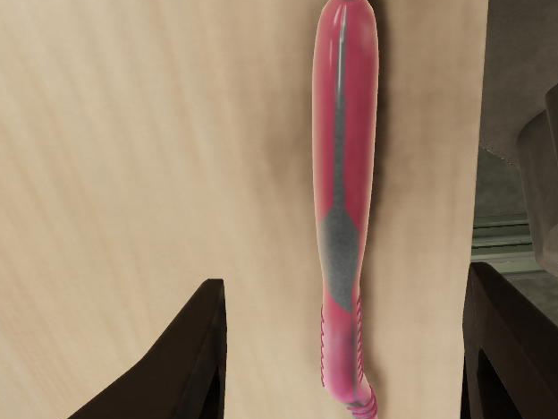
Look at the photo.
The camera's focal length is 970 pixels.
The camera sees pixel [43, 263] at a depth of 20 cm.
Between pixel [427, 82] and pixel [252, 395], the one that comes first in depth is pixel [427, 82].
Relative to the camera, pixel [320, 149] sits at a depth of 15 cm.
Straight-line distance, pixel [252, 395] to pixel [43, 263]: 7 cm.
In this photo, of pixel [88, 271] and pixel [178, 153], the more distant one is pixel [88, 271].
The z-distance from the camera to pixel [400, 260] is 20 cm.
